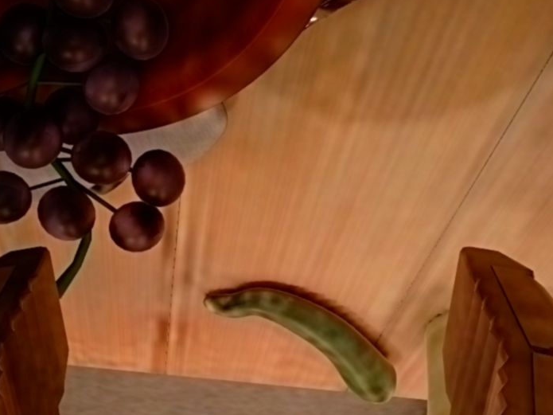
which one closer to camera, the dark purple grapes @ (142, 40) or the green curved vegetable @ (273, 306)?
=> dark purple grapes
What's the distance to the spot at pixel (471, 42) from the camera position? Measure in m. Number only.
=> 0.258
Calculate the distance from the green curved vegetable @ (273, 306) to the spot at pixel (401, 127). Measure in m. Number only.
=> 0.148
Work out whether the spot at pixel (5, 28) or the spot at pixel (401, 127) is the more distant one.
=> spot at pixel (401, 127)
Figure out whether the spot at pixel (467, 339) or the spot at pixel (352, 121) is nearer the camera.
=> spot at pixel (467, 339)
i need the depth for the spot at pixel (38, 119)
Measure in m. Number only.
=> 0.172
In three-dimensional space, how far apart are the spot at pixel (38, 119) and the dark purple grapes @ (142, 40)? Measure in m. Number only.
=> 0.036
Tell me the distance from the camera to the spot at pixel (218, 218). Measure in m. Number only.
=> 0.347
